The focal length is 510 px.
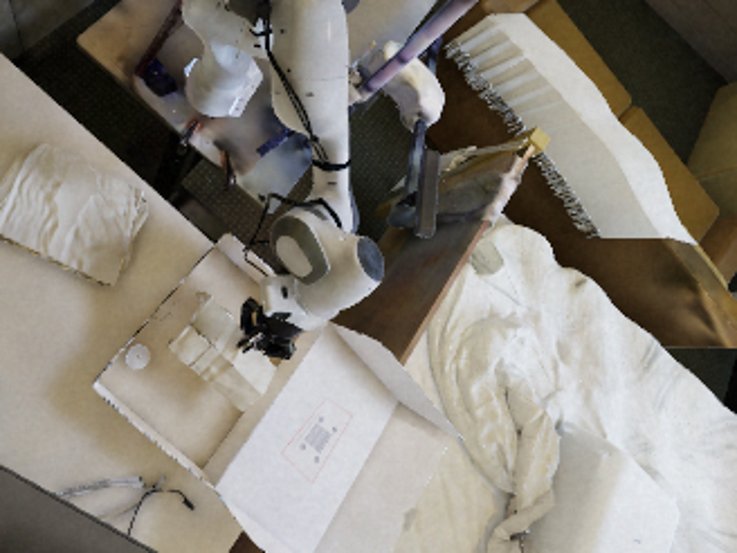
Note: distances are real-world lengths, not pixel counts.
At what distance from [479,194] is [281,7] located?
1.07 m

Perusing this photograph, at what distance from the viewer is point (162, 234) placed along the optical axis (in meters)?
1.12

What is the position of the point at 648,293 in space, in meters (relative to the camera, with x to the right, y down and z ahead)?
(1.083, 0.009, 2.372)

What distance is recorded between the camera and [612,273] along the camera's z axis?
242.0cm

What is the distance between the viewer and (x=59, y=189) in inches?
38.08

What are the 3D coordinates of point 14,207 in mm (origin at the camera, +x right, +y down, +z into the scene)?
(-736, -146, 927)

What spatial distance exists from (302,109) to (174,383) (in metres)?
0.72

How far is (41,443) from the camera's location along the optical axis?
3.217 ft

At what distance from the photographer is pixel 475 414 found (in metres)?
1.68

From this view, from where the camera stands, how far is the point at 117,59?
3.836 ft

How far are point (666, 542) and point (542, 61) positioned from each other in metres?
1.52

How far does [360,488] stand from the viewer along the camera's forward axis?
1239 millimetres

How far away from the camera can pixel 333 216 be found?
2.652 feet

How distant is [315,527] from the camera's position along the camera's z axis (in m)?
1.18

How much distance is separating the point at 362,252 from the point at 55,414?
73.1 cm

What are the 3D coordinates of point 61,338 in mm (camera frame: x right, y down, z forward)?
(-653, 118, 1006)

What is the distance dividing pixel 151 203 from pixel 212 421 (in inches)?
19.82

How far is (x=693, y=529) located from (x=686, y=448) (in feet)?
0.81
